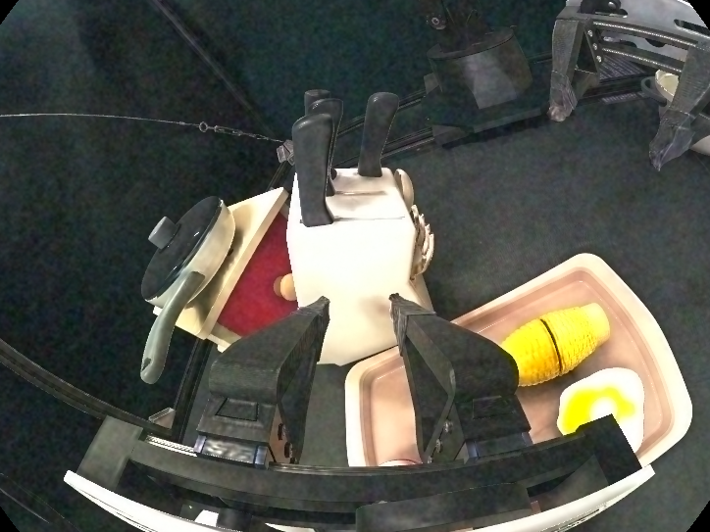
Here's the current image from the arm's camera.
### Find how much deeper the dark lid at pixel (176,237) is than the yellow toy corn at pixel (579,336) in this image. Use m. Answer in a sentence.
The depth of the dark lid at pixel (176,237) exceeds that of the yellow toy corn at pixel (579,336) by 0.091 metres.

### So is the dark handled knife at pixel (380,117) further from the camera than 0.08 metres, would you say? (yes/no)
yes

### what is distance of the spot at (216,275) to the camera
Use m. Answer in a sentence.
The spot at (216,275) sits 0.225 metres from the camera.

### If you measured from the camera, would the knife block at pixel (316,163) or the frying pan at pixel (211,264) be closer? Answer in a sentence.
Weighing the knife block at pixel (316,163) against the frying pan at pixel (211,264) for camera distance, the nearer is the knife block.

### Depth estimate for the spot at (574,317), please. Use m. Answer in a sentence.
The spot at (574,317) lies at roughly 0.131 metres from the camera.

### Q: distance between the dark handled knife at pixel (380,117) and the frying pan at pixel (211,264)? Use m. Answer in a sentence.
The distance separating the dark handled knife at pixel (380,117) and the frying pan at pixel (211,264) is roughly 0.159 metres.

### Compute the norm of the vector from the knife block at pixel (316,163) to the spot at (612,373). Use m. Reply in plain English.
Straight-line distance, the knife block at pixel (316,163) to the spot at (612,373): 0.184 metres.

